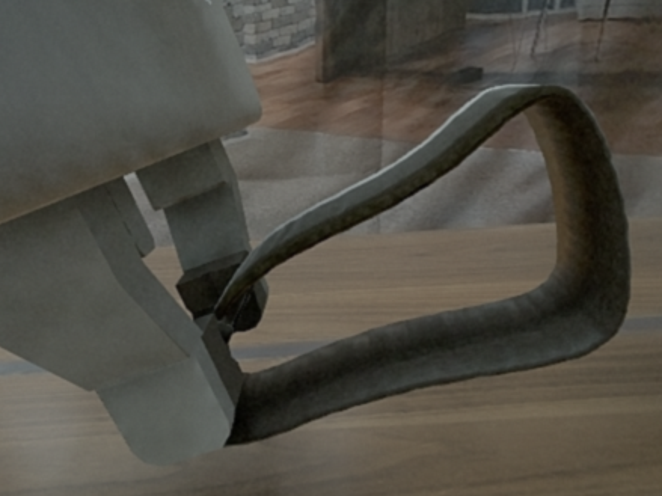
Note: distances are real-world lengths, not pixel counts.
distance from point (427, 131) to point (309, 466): 45.0 cm
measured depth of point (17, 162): 3.3 cm
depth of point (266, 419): 9.6 cm
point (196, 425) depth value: 7.3 cm
